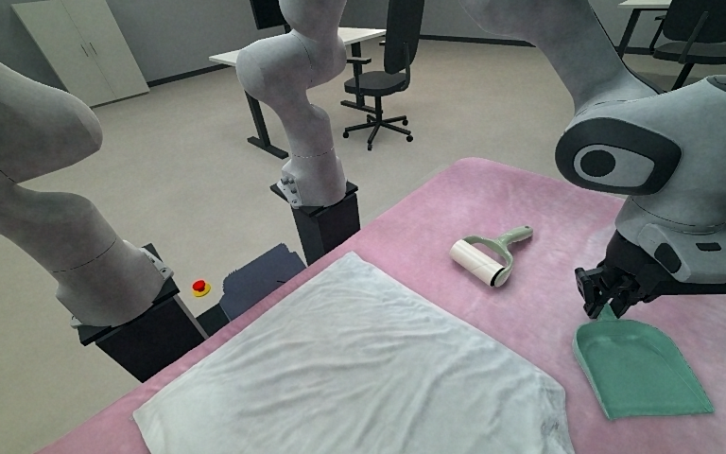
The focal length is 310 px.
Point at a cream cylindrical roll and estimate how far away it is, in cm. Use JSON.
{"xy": [485, 268], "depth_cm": 57.3}
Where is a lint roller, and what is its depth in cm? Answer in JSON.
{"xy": [522, 235], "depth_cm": 64.4}
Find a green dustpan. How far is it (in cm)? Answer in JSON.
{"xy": [631, 360], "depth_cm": 46.1}
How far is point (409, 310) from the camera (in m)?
0.560
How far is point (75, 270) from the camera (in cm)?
50.9
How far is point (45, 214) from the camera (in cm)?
45.9
